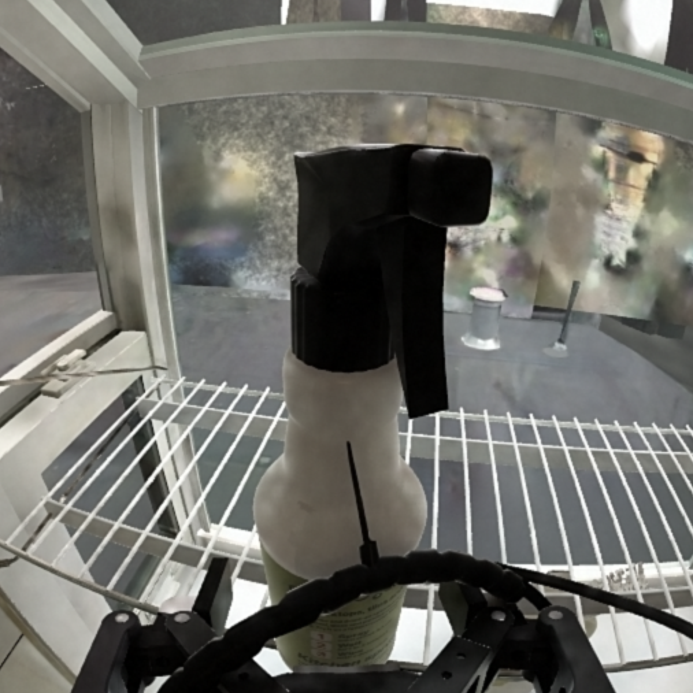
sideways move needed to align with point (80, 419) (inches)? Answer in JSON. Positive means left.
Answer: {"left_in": 9.3}
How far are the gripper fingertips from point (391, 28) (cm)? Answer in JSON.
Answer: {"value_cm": 38.3}
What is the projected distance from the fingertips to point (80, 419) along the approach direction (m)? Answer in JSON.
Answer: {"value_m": 0.206}
